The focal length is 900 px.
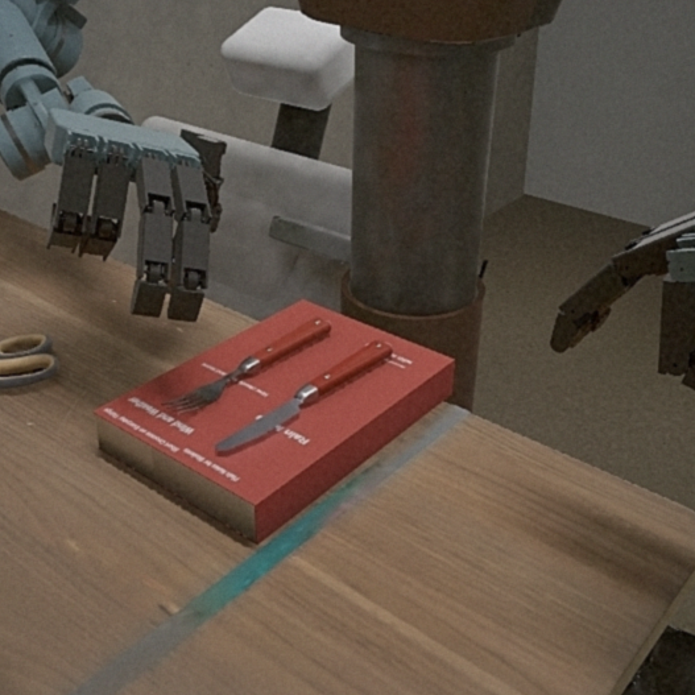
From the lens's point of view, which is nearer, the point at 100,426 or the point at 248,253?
the point at 100,426

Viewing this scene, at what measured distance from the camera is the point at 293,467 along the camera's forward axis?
61.2 centimetres

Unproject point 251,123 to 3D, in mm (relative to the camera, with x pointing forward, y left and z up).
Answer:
(2245, 241, 560)

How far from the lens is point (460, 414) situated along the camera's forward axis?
2.392 ft

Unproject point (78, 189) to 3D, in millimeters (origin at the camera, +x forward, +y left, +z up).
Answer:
(638, 191, 112)

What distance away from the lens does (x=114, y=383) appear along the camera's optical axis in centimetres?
76.3

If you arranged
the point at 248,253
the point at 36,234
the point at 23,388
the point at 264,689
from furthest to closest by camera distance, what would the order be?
the point at 248,253, the point at 36,234, the point at 23,388, the point at 264,689

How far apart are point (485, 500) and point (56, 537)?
29.6 centimetres

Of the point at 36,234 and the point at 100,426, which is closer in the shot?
the point at 100,426

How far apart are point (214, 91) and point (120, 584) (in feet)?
5.689

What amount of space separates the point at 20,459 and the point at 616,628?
17.16 inches

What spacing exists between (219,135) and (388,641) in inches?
36.09

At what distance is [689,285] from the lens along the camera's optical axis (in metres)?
0.434

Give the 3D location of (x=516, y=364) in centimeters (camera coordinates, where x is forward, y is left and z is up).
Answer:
(246.4, -46.5, -4.7)

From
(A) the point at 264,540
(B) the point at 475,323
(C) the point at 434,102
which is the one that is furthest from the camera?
(B) the point at 475,323

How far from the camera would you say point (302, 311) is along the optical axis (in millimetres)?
806

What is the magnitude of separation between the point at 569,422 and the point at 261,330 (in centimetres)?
159.5

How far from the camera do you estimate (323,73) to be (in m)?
1.127

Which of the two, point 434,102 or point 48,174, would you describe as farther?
point 48,174

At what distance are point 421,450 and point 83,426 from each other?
10.47 inches

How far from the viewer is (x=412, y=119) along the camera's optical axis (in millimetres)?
814

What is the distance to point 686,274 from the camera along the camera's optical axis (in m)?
0.431

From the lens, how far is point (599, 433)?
7.190 feet
